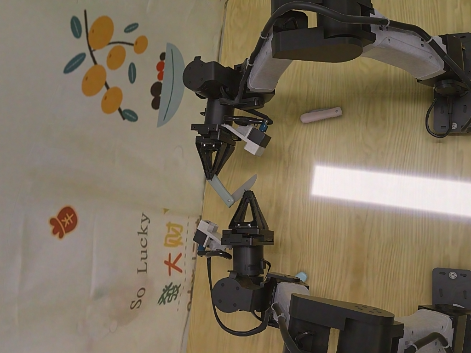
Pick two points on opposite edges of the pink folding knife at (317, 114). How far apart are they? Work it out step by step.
Physical size ≈ 9.1 cm
Edge pixels: (300, 118), (341, 109)
Size in the image = sqrt((341 - 300)^2 + (118 - 109)^2) = 42 px
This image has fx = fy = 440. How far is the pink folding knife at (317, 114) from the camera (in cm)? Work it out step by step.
Depth = focal length * physical size / size in the image = 440 * 9.1 / 42 = 95.3 cm
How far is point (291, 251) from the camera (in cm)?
97.5
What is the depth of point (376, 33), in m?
0.640
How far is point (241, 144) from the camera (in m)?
1.057
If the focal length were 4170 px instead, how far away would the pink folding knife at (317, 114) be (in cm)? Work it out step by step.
Depth = focal length * physical size / size in the image = 4170 * 9.1 / 42 = 903.5 cm
